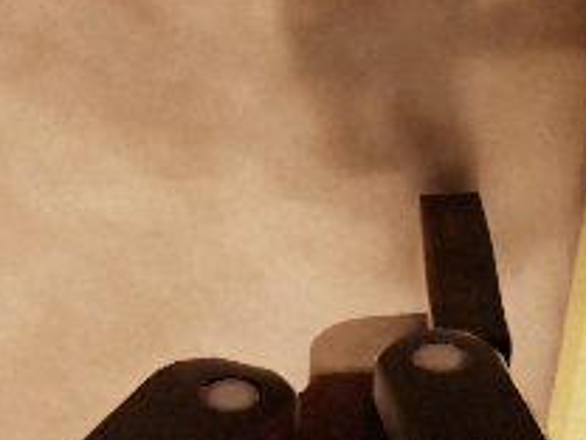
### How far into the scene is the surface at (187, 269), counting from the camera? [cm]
approximately 17.7cm

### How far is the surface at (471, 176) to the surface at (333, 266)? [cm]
approximately 2.2cm

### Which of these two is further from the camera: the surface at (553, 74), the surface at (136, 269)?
the surface at (136, 269)

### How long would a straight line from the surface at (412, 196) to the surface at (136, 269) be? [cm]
approximately 3.6cm

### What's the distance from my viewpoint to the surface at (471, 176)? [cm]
approximately 16.4cm

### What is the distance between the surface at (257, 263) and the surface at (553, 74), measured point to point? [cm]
approximately 4.4cm

